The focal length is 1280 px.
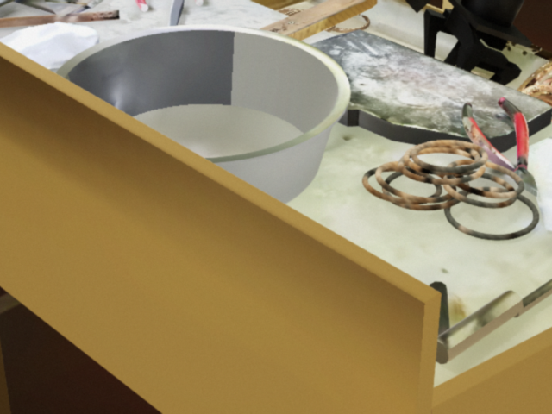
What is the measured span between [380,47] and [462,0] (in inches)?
5.03

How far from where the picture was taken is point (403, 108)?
1125 mm

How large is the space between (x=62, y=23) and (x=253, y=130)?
0.28 metres

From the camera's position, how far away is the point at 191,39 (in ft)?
3.62

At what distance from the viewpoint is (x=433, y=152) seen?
1062 mm

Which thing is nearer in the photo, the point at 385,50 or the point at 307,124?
the point at 307,124

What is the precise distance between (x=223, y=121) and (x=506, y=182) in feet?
0.83

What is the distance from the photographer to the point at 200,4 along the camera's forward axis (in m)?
1.35

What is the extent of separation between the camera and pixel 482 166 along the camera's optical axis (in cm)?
102.5

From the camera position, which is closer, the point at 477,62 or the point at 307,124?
the point at 307,124

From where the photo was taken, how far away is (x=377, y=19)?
1.53 meters

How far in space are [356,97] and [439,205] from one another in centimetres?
17.5

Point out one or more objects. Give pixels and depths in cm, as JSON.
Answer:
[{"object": "mottled ring", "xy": [458, 181], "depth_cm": 100.3}, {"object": "long thin metal rod", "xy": [492, 316], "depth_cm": 87.7}]

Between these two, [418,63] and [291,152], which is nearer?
[291,152]

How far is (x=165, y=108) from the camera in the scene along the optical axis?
44.04 inches

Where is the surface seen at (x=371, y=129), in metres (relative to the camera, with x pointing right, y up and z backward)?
(0.083, 0.068, -1.123)

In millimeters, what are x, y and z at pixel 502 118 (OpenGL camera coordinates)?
(196, 76, -1109)

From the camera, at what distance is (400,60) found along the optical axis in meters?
1.20
